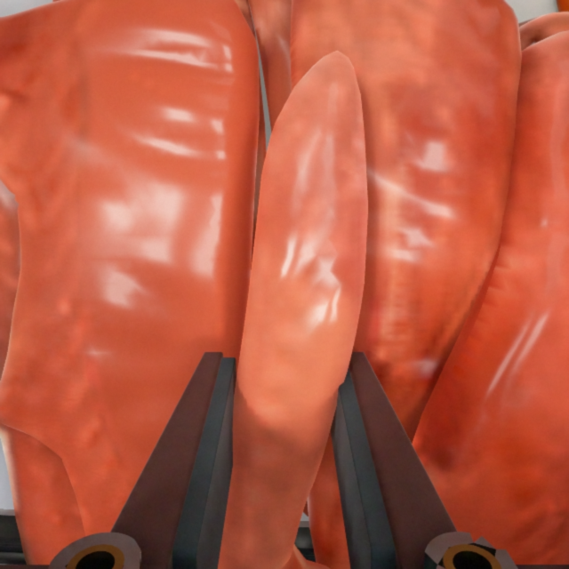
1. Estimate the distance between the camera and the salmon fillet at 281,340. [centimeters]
About 10.6 cm.
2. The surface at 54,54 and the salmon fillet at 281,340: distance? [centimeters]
About 9.6 cm.
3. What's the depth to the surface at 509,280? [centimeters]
About 11.7 cm.
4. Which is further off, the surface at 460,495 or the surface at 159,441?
The surface at 460,495.
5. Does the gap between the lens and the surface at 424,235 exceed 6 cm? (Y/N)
Y.
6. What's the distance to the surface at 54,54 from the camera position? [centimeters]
About 14.0 cm.
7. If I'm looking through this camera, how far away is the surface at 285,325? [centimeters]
About 10.5 cm.
